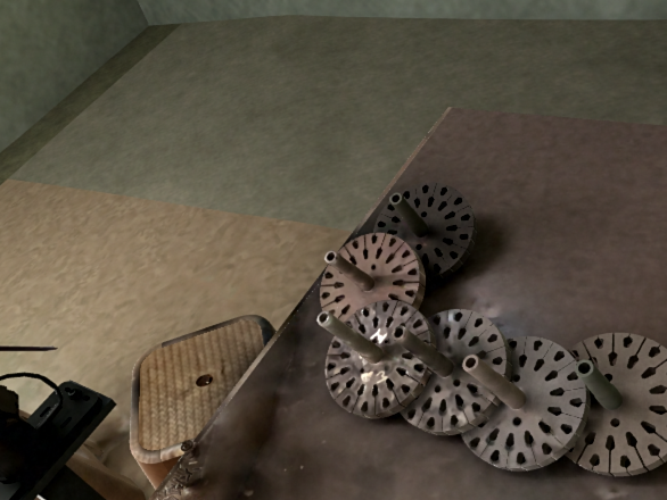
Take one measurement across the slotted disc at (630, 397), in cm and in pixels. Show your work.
Physical size: about 12.6 cm
Edges: (629, 476), (632, 334)
Apparent size = sqrt((632 - 629)^2 + (476 - 334)^2) = 142 px
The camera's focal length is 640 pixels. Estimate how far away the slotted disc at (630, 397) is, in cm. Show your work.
Distance = focal length * physical size / apparent size = 640 * 12.6 / 142 = 56.8 cm
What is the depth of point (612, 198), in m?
0.79
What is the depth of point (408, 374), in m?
0.63
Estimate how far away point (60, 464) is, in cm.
71.4
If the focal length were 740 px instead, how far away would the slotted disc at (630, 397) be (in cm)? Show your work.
Distance = focal length * physical size / apparent size = 740 * 12.6 / 142 = 65.7 cm
